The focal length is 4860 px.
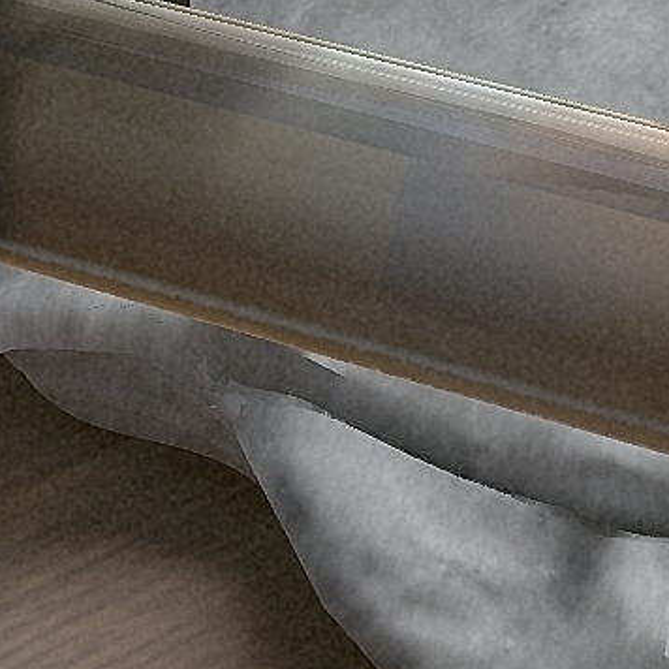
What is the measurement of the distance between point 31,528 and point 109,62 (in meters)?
0.225

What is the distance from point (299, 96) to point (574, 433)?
0.191m

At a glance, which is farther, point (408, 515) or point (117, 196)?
point (408, 515)

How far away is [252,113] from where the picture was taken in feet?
1.848

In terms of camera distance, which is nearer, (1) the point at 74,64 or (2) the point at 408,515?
(1) the point at 74,64

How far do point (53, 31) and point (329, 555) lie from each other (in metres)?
0.178

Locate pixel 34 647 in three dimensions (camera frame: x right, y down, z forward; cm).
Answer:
(-4.8, 5.0, 77.1)

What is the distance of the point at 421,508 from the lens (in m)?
0.745

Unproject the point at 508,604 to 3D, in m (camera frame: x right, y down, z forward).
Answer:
(0.026, 0.041, 0.736)

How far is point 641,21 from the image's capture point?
0.799 m

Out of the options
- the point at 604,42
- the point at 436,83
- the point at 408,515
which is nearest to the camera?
the point at 436,83

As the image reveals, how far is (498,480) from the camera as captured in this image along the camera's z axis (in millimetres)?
752

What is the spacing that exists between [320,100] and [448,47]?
0.235m

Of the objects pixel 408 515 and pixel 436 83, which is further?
pixel 408 515

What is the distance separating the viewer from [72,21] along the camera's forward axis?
0.583 metres

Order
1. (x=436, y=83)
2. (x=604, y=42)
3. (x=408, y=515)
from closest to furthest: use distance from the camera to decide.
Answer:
(x=436, y=83) < (x=408, y=515) < (x=604, y=42)

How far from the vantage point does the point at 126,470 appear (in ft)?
2.627

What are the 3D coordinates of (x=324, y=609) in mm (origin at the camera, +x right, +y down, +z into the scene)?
(-2, 44, 777)

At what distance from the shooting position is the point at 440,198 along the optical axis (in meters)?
0.547

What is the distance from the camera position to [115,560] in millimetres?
785

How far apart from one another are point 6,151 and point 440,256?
0.206 feet

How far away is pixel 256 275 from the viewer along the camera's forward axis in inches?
22.16

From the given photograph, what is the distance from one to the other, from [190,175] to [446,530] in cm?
18.8
